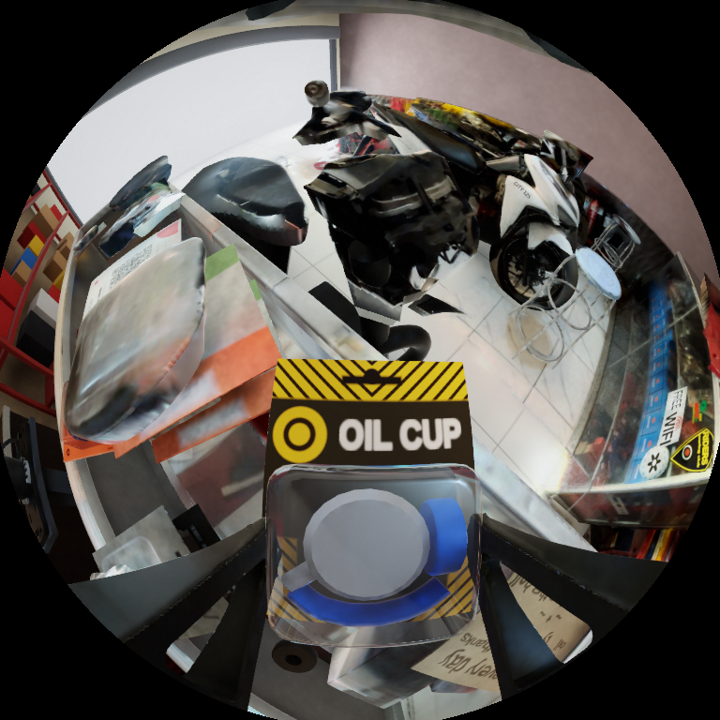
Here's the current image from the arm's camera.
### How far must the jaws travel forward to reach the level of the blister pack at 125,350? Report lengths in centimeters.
3.1 cm

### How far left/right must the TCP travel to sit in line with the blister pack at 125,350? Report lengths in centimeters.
12.7 cm to the left

